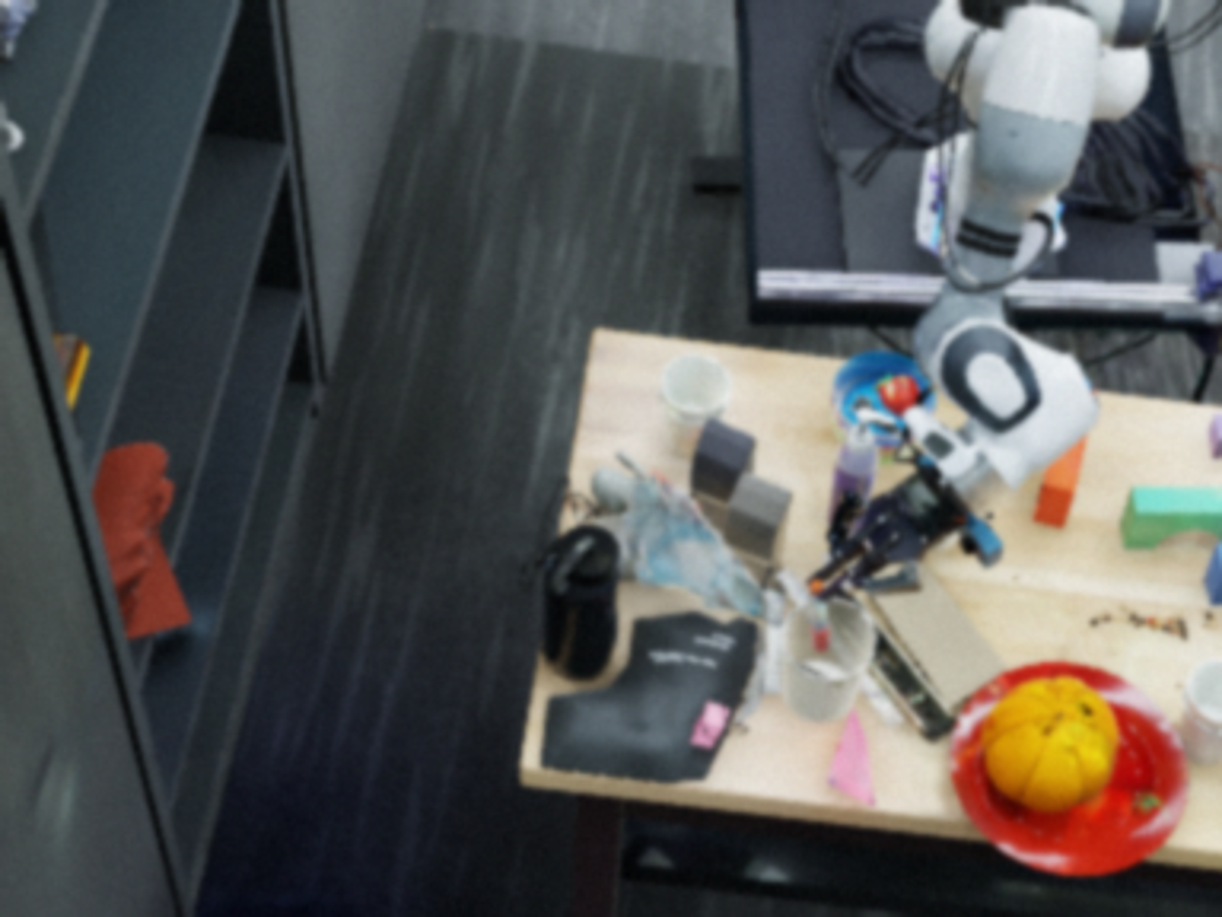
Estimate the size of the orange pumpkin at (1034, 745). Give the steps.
True span ≈ 14.2 cm
Endpoints: (980, 745), (1116, 745)
Apparent span = 1116 - 980 = 136 px
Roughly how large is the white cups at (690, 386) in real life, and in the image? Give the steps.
True span ≈ 7.9 cm
Endpoints: (661, 386), (731, 386)
Apparent span = 731 - 661 = 70 px
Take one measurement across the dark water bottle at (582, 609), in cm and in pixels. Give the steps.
True span ≈ 7.5 cm
Endpoints: (544, 608), (617, 611)
Apparent span = sqrt((617 - 544)^2 + (611 - 608)^2) = 73 px
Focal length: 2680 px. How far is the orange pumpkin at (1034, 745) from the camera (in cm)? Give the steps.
Depth = focal length * true span / apparent span = 2680 * 14.2 / 136 = 279.8 cm
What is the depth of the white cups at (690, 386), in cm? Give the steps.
Depth = focal length * true span / apparent span = 2680 * 7.9 / 70 = 302.5 cm
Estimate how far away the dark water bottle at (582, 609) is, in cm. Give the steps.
Depth = focal length * true span / apparent span = 2680 * 7.5 / 73 = 275.3 cm
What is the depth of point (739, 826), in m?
2.909
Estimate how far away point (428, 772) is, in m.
3.899
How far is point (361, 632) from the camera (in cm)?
401.9
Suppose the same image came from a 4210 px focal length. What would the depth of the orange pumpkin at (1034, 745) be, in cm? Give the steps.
Depth = focal length * true span / apparent span = 4210 * 14.2 / 136 = 439.6 cm
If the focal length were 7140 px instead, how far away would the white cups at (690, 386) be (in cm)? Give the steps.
Depth = focal length * true span / apparent span = 7140 * 7.9 / 70 = 805.8 cm
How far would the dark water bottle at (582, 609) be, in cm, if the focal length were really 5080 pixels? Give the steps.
Depth = focal length * true span / apparent span = 5080 * 7.5 / 73 = 521.9 cm
